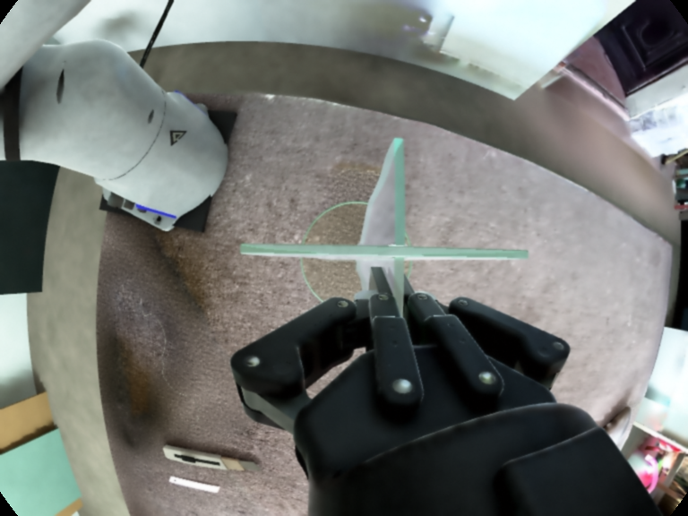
As for the surface at (529, 369) and the surface at (270, 294), the farther away is the surface at (270, 294).
As for the surface at (262, 359) and the utility knife seen at (190, 457), the farther away is the utility knife seen at (190, 457).
The distance between the lens and the surface at (226, 154) is thirty-four centimetres.
In this image, the depth of the clear green glass structure seen at (353, 240) is roughly thirty-three centimetres.
From the viewpoint of this photo, the surface at (231, 515) is thirty-five centimetres away.
